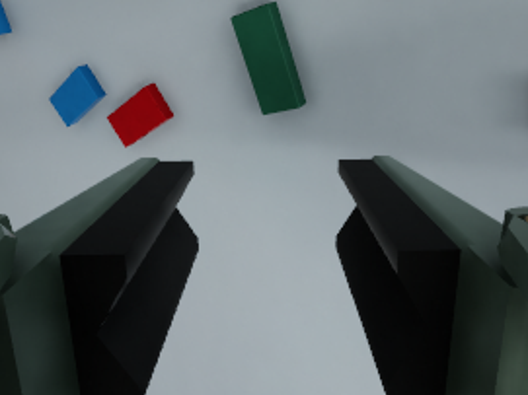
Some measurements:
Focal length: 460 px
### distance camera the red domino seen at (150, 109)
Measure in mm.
Depth: 243 mm.

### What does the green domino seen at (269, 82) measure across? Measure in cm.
Around 2.1 cm, I'd say.

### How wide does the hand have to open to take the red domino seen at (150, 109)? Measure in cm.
I'd put it at 2.1 cm.

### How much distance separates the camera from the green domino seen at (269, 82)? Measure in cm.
Roughly 19.7 cm from the viewpoint.

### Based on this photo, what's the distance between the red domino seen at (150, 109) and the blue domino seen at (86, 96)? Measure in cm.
Approximately 5.1 cm.

